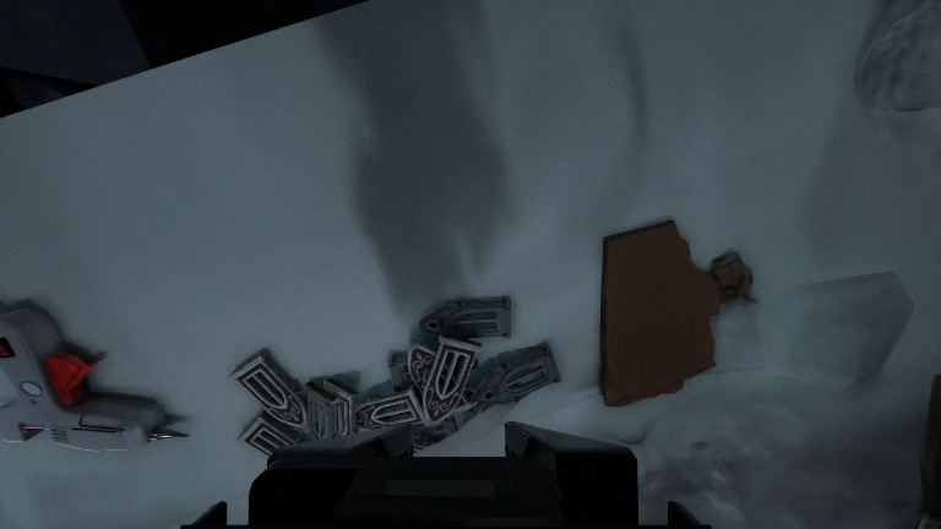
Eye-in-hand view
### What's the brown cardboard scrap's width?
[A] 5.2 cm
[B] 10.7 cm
B

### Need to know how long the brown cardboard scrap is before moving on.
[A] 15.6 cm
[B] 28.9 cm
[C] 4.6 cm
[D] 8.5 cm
A

